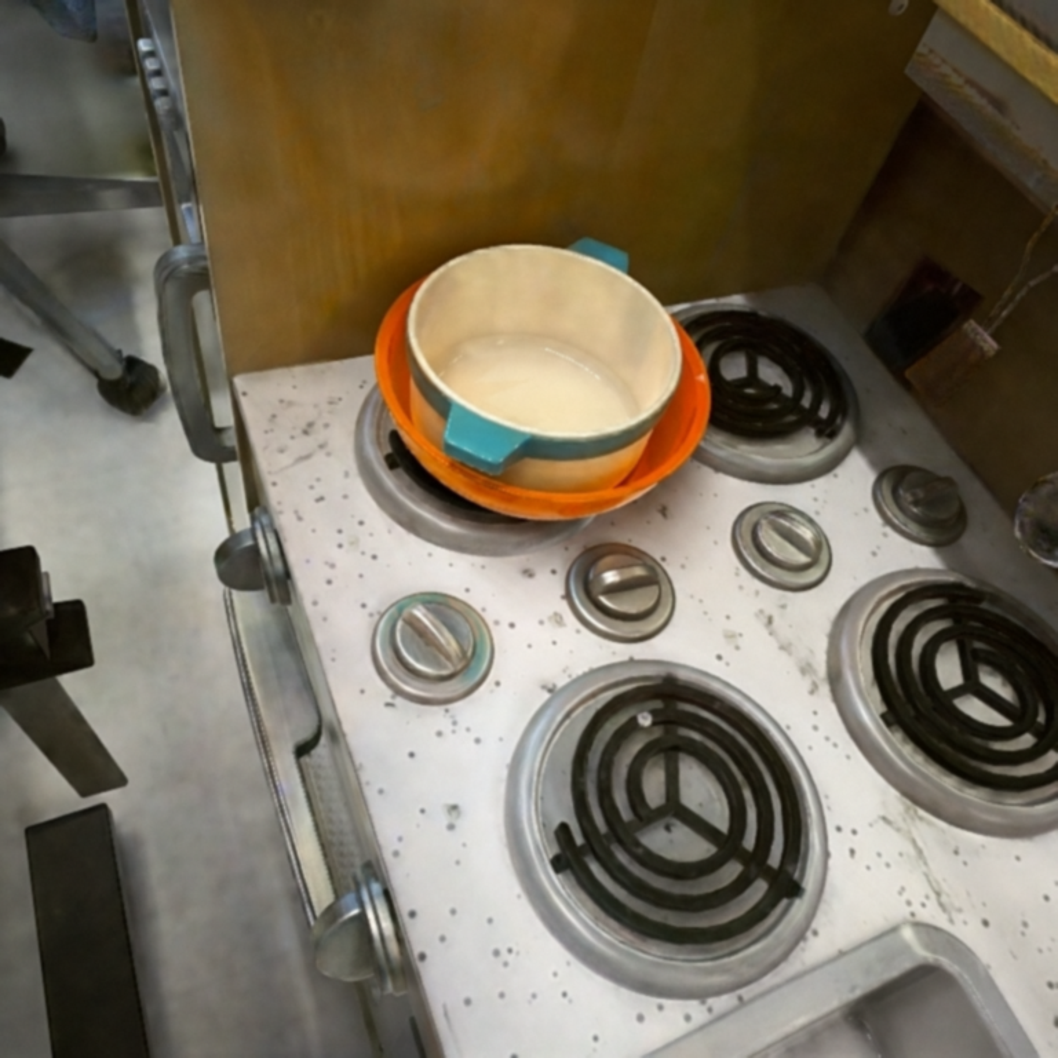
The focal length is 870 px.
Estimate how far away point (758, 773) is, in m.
0.356
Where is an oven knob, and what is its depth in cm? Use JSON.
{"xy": [350, 948], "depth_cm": 35.4}
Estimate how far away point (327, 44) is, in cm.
33.3
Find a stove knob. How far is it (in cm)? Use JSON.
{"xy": [447, 655], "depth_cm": 36.4}
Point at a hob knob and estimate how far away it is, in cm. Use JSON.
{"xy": [773, 531], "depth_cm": 44.0}
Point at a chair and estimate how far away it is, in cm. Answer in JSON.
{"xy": [123, 382], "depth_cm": 105.5}
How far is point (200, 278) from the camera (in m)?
0.446
